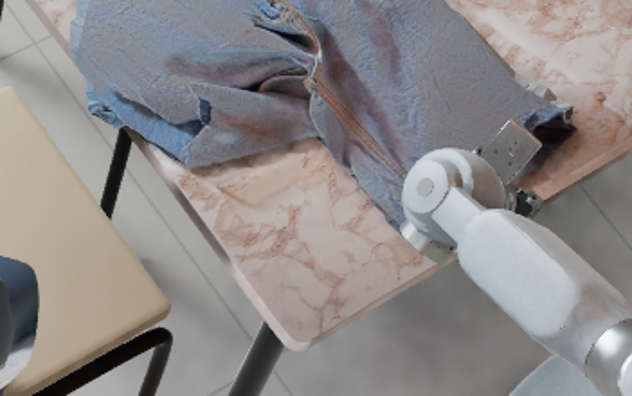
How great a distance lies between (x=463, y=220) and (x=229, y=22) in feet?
1.68

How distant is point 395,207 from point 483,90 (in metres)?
0.20

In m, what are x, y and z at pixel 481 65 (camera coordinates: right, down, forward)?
(0.192, -0.154, 2.325)

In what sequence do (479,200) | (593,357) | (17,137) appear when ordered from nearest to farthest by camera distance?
1. (593,357)
2. (479,200)
3. (17,137)

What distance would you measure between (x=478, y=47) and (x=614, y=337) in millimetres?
659

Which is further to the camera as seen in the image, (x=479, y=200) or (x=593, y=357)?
(x=479, y=200)

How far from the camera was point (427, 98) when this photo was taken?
7.501 ft

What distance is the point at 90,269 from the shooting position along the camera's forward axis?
246.5cm

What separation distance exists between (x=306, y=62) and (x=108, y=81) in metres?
0.23

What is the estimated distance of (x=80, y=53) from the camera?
221.4cm

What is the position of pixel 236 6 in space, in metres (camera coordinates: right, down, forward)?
(-0.090, -0.218, 2.286)

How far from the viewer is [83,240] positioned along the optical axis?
248.1cm

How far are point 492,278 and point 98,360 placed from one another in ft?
2.49

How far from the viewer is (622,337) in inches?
68.82

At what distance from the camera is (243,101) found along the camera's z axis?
2228 millimetres

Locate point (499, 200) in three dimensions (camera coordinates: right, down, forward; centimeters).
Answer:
(17.7, 0.3, 192.8)

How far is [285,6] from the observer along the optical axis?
230.1 centimetres

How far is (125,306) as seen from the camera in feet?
8.04

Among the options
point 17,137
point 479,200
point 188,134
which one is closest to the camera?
point 479,200

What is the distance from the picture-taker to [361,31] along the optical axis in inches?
90.92

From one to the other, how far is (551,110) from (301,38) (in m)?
0.30

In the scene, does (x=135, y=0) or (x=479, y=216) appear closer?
(x=479, y=216)
